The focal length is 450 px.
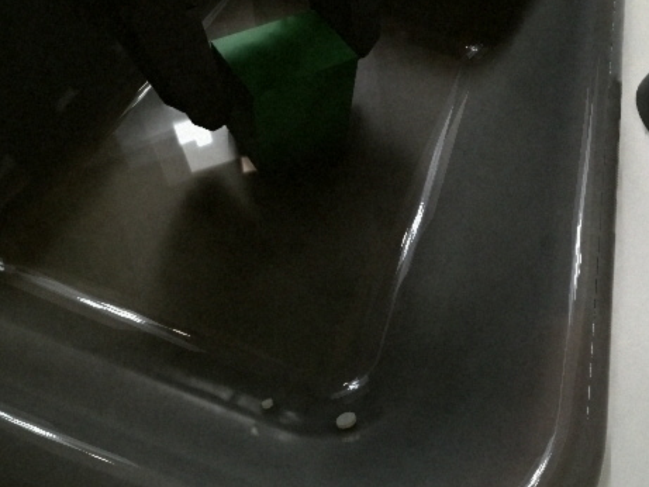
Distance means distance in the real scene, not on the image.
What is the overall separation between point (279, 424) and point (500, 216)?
0.076 meters

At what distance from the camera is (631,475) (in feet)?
0.217

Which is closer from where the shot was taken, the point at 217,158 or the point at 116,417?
the point at 116,417

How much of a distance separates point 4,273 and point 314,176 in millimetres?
97

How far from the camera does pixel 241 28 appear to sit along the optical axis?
19.7cm

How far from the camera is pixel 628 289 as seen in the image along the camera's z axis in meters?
0.081

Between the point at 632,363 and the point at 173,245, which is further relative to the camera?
the point at 173,245

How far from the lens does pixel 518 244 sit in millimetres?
97

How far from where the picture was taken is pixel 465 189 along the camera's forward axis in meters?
0.148

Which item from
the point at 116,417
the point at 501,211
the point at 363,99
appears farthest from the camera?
the point at 363,99

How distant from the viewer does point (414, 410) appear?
104mm

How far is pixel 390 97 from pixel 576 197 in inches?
4.47

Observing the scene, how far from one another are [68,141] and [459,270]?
0.137 metres

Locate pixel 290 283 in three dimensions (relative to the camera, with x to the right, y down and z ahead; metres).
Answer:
(-0.010, 0.012, 0.141)

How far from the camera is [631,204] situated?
91 millimetres

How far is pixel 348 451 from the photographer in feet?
0.317

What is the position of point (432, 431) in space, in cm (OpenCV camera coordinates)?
(2.2, 3.7, 8.9)
